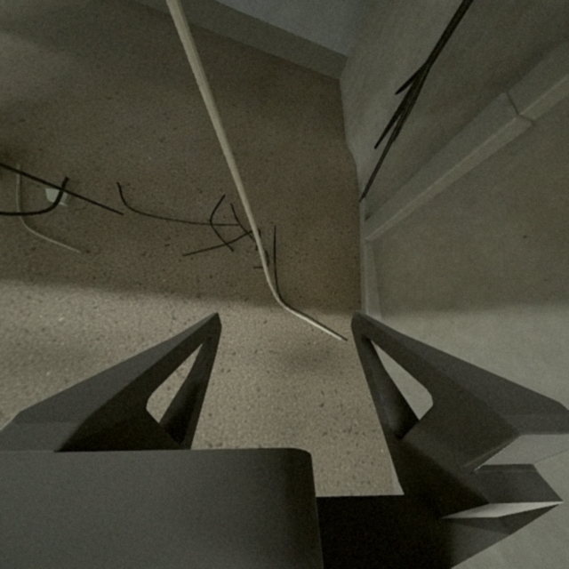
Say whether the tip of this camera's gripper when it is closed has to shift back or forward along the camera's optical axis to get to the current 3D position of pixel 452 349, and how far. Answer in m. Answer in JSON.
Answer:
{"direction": "forward", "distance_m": 0.270}

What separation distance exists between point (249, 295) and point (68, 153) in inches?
29.38

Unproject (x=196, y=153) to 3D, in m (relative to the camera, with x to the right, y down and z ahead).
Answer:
(-0.343, -0.508, 0.663)

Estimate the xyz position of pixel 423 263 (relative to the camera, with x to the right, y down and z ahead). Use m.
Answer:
(0.384, -0.058, 0.472)

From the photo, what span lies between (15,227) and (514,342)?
1.176 m

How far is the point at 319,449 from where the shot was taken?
0.474 m

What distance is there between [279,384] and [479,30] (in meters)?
1.009

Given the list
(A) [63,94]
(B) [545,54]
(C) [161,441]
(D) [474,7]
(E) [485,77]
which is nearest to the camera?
(C) [161,441]

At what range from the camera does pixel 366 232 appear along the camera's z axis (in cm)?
67.0

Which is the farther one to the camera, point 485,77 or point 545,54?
point 485,77

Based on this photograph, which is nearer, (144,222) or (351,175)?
(144,222)

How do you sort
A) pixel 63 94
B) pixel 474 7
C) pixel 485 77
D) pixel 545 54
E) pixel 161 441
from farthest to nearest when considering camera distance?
1. pixel 63 94
2. pixel 474 7
3. pixel 485 77
4. pixel 545 54
5. pixel 161 441

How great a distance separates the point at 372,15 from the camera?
76.0 cm

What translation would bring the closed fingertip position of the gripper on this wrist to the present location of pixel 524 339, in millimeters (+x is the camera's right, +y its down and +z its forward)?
(406, 70, 175)

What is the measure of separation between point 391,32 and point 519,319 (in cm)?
104.7

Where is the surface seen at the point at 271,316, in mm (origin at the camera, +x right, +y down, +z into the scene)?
(-41, 101, 549)

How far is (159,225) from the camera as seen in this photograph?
55.3 centimetres

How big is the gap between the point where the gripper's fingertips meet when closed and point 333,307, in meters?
0.523

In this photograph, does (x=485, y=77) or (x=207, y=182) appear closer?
(x=485, y=77)

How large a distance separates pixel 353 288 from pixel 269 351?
0.380m

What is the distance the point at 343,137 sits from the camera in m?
0.893

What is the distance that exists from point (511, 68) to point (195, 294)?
0.875 metres

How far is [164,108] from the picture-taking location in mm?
691

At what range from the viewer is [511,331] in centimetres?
30.5

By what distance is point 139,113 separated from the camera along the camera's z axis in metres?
0.657

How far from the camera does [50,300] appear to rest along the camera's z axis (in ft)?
1.433

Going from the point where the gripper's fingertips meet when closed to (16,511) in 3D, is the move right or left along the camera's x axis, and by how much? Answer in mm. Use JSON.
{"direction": "left", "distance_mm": 48}
